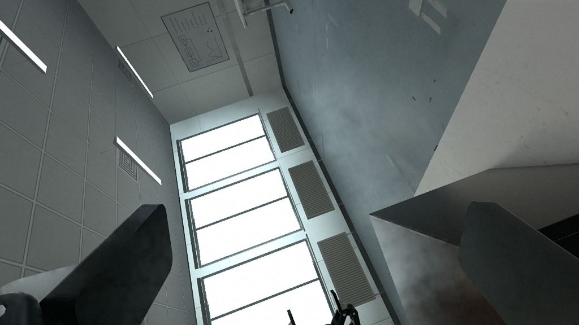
lens-to-pixel column 438, row 181 distance (cm):
64.3
distance from pixel column 438, row 181 to pixel column 392, row 225 (cm):
33.3
camera-to-pixel column 488, row 56 distance (cm):
40.4
viewer distance to pixel column 433, row 261 (cm):
28.9
depth of pixel column 479, row 317 (cm):
24.2
real distance pixel column 456, row 159 to pixel column 488, row 56 (cm):
20.6
